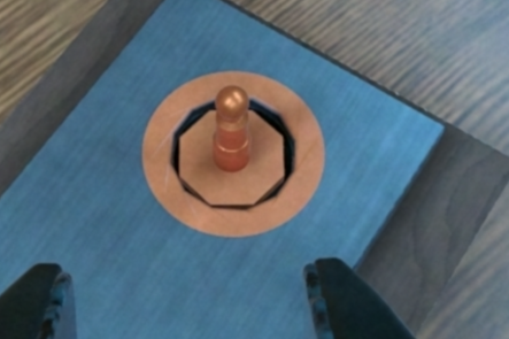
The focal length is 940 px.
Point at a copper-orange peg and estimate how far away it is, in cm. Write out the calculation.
Position in the image: (252, 154)
Edge pixels: (197, 121), (269, 193)
Span in the image = √((269 - 197)² + (193 - 121)²) = 102 px
Actual span ≈ 2.1 cm
Depth = focal length · actual span / span in the image = 940 · 2.1 / 102 = 19.4 cm
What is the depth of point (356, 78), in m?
0.191
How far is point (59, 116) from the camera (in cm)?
20.3
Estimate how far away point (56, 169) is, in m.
0.184
